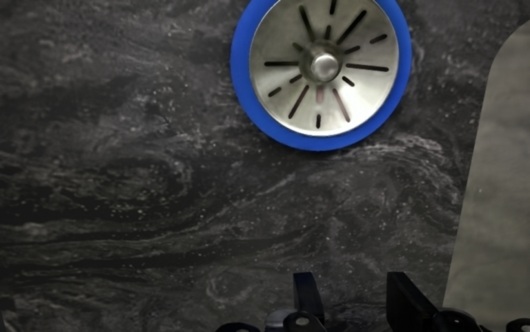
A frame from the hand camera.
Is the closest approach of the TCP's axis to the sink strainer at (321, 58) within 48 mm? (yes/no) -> No.
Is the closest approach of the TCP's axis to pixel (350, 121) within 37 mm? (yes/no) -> No.
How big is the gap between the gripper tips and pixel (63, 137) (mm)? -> 219
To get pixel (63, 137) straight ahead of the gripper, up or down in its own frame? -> up
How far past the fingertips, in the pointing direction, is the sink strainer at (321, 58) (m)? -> 0.067
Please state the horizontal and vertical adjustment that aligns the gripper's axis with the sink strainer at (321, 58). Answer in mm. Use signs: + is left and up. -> 4, 105
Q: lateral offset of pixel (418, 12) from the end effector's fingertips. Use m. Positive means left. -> -0.059
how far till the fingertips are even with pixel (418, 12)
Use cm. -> 9.3
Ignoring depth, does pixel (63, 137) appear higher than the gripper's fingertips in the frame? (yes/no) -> Yes.
